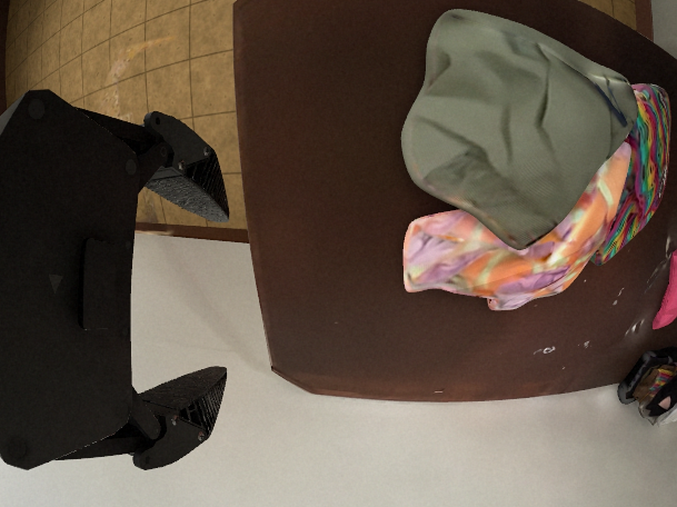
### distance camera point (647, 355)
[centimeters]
Roughly 44.1 centimeters.

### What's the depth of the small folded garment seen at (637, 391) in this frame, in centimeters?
It's roughly 45.0 centimeters from the lens.

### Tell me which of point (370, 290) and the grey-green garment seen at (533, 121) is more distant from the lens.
Point (370, 290) is deeper.

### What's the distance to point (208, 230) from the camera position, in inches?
It's about 54.3 inches away.

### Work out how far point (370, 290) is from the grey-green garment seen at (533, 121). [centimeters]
roughly 33.5 centimeters

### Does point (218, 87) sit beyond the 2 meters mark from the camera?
Nope.

